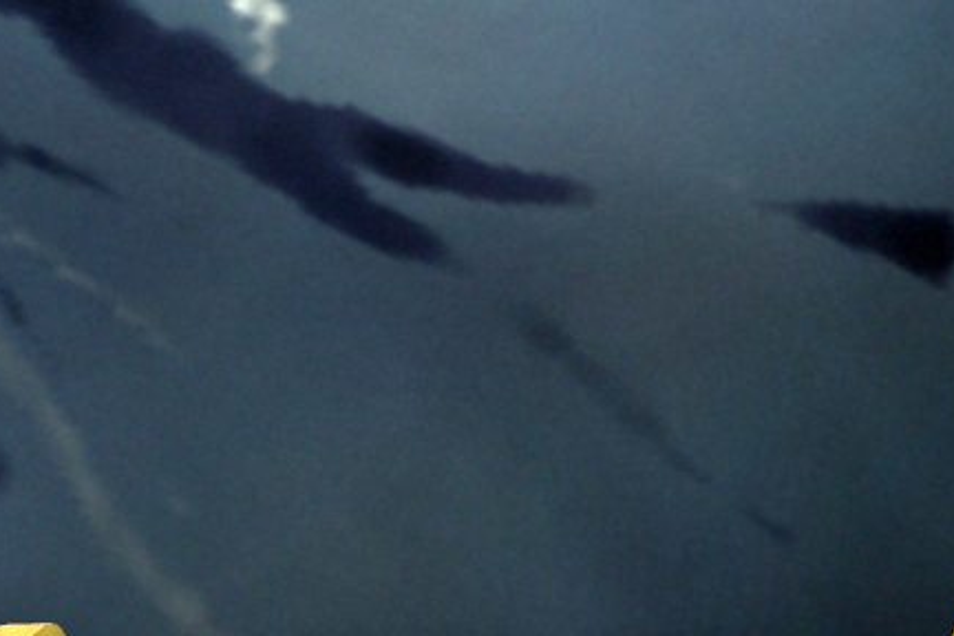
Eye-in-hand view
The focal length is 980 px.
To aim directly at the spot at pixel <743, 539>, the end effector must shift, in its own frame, down.
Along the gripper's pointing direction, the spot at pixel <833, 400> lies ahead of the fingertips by 4.2cm.
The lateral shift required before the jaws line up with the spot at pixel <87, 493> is 5.5cm left.
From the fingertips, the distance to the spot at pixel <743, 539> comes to 4.7cm.
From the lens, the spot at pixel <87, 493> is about 12.5cm away.
